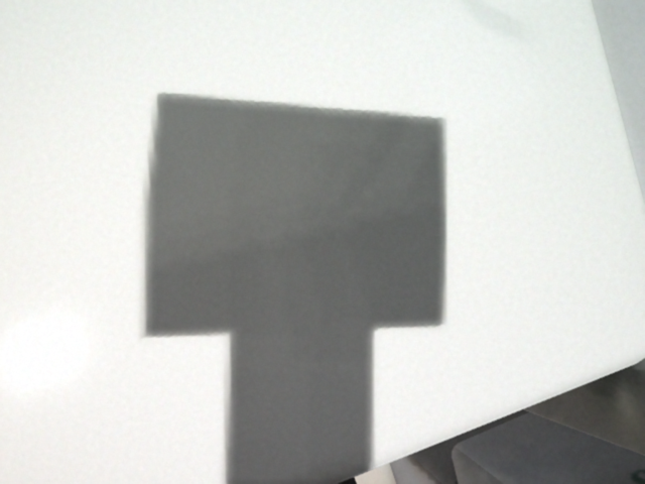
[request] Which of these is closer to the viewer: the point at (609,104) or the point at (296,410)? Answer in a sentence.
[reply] When the point at (609,104) and the point at (296,410) are compared by distance to the camera, the closer is the point at (296,410).
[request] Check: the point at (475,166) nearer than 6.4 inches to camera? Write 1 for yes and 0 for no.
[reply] 1
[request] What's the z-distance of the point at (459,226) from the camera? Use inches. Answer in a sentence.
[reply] The camera is separated from the point at (459,226) by 3.1 inches.
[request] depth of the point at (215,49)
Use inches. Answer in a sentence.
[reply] The point at (215,49) has a depth from the camera of 2.8 inches.
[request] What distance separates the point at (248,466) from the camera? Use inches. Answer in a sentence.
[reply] In this image, the depth of the point at (248,466) is roughly 2.6 inches.
